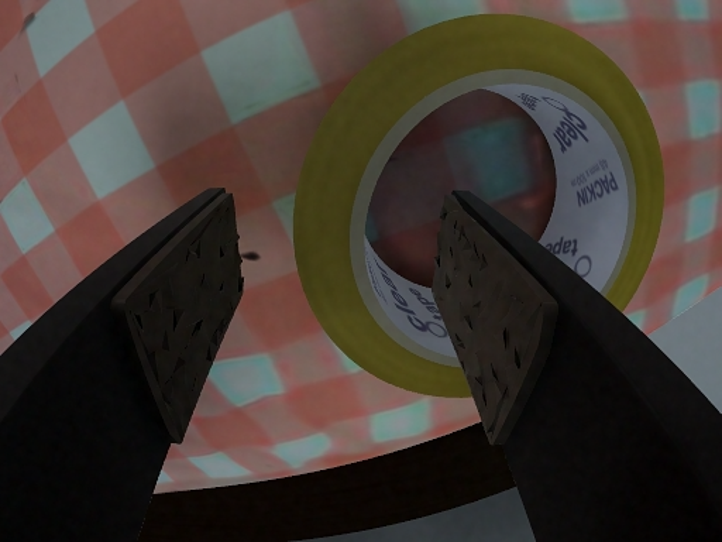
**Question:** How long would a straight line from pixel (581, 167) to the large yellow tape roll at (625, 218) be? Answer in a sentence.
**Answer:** distance from pixel (581, 167) to the large yellow tape roll at (625, 218) is roughly 2.4 centimetres

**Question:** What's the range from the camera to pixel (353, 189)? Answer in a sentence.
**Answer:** In this image, the depth of pixel (353, 189) is roughly 7.8 centimetres.

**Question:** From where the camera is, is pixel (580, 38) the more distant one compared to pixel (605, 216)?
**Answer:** no

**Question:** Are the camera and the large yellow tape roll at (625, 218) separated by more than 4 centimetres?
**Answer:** yes

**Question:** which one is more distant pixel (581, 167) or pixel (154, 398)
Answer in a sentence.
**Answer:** Comparing pixel (581, 167) with pixel (154, 398), the object at greater depth is pixel (581, 167).

